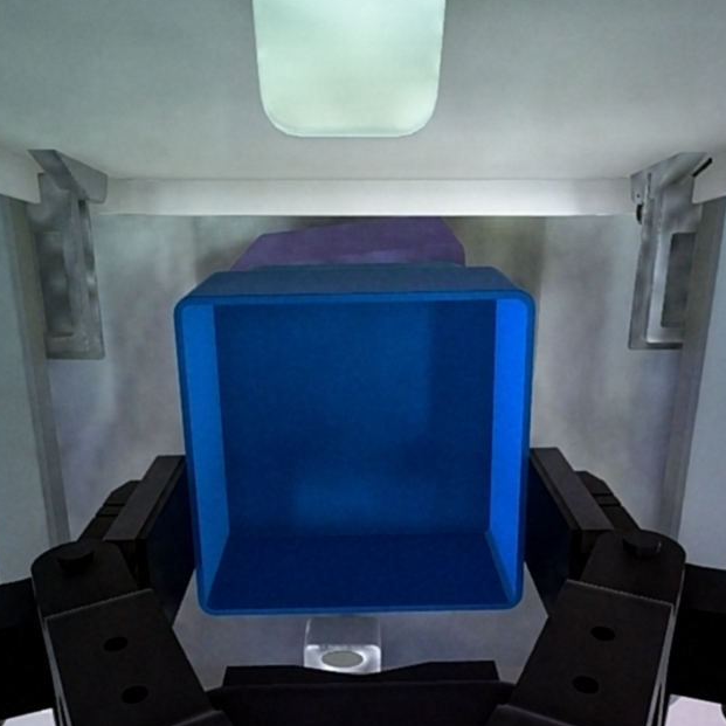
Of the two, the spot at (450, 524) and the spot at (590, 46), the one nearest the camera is the spot at (590, 46).
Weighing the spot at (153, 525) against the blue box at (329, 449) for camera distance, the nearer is the spot at (153, 525).
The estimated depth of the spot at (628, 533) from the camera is 10.9 centimetres.
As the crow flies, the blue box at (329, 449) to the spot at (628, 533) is 8.0 centimetres.
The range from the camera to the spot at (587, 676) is 7.4 centimetres.
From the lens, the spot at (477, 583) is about 15.9 centimetres away.
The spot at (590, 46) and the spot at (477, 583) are 11.7 centimetres apart.
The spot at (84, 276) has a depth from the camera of 13.8 centimetres.
